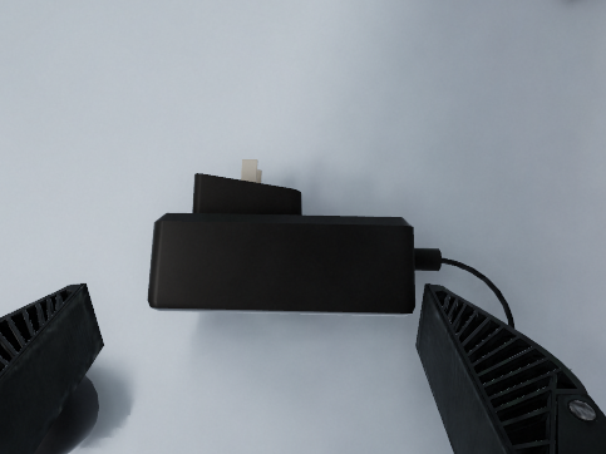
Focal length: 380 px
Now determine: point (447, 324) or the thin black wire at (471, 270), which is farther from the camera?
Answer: thin black wire at (471, 270)
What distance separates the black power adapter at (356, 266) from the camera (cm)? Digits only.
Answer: 12.0
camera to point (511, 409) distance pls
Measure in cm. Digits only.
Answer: 8.0
